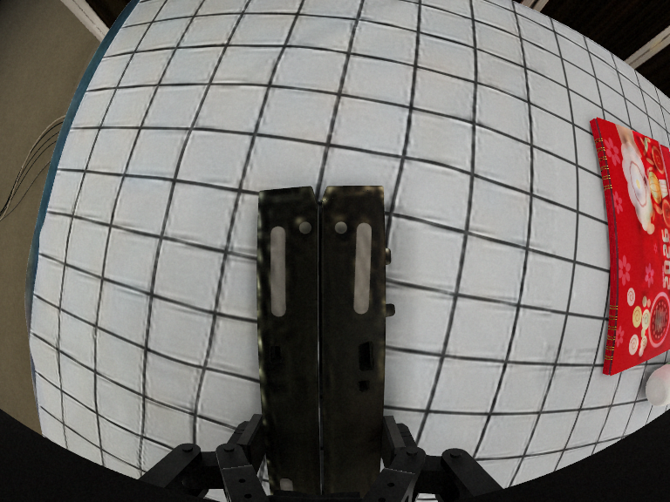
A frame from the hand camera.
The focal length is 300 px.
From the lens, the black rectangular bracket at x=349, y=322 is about 0.143 m away.
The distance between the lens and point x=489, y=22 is 0.183 m.
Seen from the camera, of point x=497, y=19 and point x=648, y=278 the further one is point x=497, y=19.
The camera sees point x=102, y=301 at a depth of 0.168 m.
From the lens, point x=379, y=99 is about 0.176 m away.
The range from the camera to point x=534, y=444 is 0.159 m.
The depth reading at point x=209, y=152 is 0.174 m.
